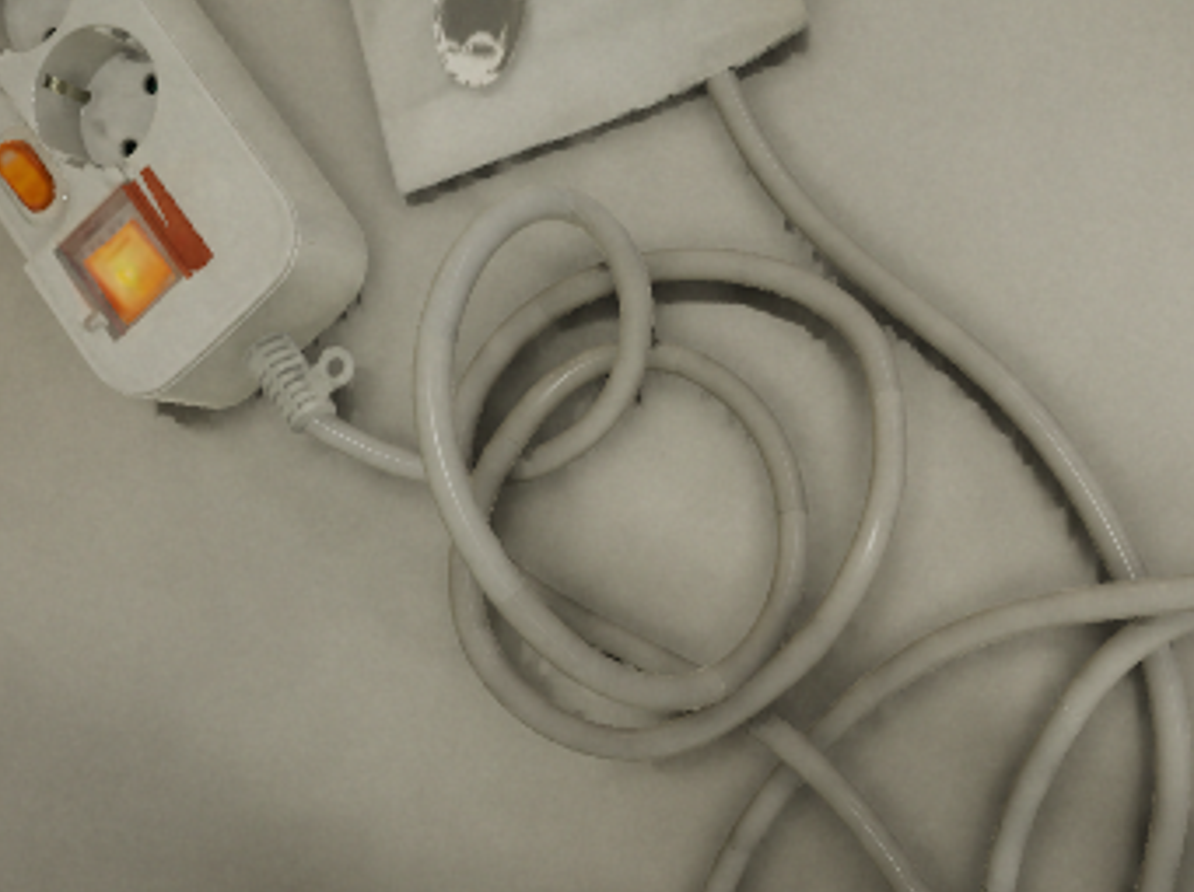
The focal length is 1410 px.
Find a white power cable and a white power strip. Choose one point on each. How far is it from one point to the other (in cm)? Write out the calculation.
White power cable: pixel (1160, 617), depth ≈ 31.6 cm
White power strip: pixel (96, 173), depth ≈ 37.5 cm
Difference across the image ≈ 29.2 cm
Depth difference = 37.5 - 31.6 = 5.9 cm
Straight-line distance = sqrt(difference across the image^2 + depth difference^2) = sqrt(29.2^2 + 5.9^2) = 29.8 cm
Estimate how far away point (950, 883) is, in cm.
36.2
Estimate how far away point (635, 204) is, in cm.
38.1
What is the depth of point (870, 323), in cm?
33.8
